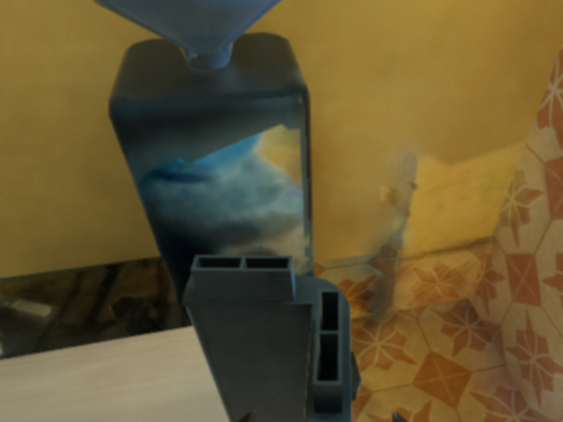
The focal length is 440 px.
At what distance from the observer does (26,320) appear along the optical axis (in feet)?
3.215

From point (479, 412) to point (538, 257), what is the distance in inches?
18.23

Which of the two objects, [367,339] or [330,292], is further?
[367,339]

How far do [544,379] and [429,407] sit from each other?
0.309 metres

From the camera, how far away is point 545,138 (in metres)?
0.957

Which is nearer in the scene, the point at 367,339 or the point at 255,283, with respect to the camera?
the point at 255,283

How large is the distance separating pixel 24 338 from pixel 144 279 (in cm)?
25.3

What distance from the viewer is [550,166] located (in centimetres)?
94.6

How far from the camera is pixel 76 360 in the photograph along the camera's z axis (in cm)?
50.2

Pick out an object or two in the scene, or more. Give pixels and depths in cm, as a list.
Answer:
- black slotted holder (284, 377): 21.3 cm

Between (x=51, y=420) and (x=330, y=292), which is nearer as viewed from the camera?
(x=330, y=292)

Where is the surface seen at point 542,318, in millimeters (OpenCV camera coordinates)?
(662, 274, 1016)

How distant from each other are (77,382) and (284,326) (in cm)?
38.8

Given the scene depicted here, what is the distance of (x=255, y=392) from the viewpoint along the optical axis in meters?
0.226

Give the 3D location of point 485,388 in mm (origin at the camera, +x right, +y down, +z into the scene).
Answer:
(590, 516, 1162)

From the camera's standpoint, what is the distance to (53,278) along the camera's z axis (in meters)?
1.069

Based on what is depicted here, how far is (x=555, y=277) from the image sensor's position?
95.5 cm

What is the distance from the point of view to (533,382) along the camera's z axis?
1076 millimetres
